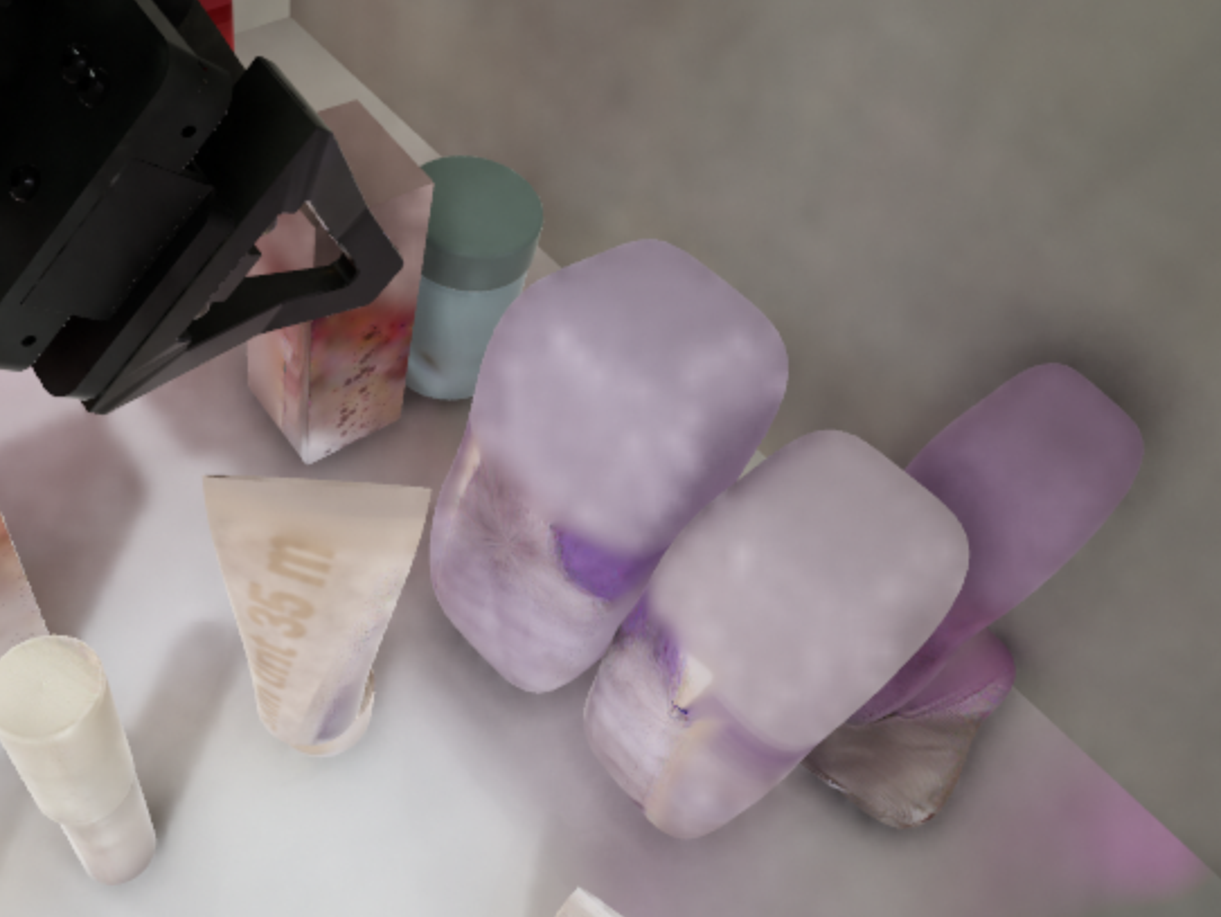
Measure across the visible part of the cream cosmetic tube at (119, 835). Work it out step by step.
Actual span ≈ 1.9 cm
Edges: (81, 864), (148, 815)
Apparent span = √((148 − 81)² + (864 − 815)²) = 83 px
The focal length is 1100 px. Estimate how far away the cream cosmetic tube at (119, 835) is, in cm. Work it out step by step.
Distance = focal length × actual span ÷ apparent span = 1100 × 1.9 ÷ 83 = 25.2 cm
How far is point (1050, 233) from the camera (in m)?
0.261
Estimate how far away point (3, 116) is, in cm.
17.3
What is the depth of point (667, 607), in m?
0.220
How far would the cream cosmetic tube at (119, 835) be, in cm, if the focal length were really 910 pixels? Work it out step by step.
Distance = focal length × actual span ÷ apparent span = 910 × 1.9 ÷ 83 = 20.8 cm
